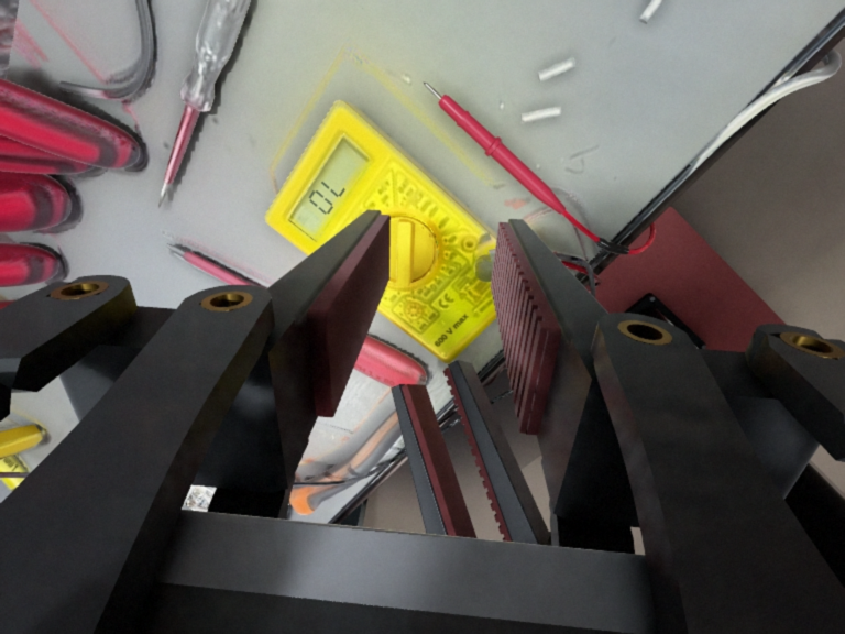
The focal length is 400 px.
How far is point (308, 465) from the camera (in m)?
0.310
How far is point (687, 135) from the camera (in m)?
0.189
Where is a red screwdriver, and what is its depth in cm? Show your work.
Position in the image: (22, 264)
Endpoints: (29, 245), (29, 285)
Apparent size = 285 - 245 = 40 px
True size ≈ 2.3 cm
Depth = focal length · true size / apparent size = 400 · 2.3 / 40 = 23.0 cm
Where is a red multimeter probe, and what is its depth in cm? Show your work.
Position in the image: (522, 174)
Endpoints: (442, 95), (560, 214)
Apparent size = √((560 - 442)² + (214 - 95)²) = 168 px
True size ≈ 8.1 cm
Depth = focal length · true size / apparent size = 400 · 8.1 / 168 = 19.3 cm
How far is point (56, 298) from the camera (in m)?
0.050
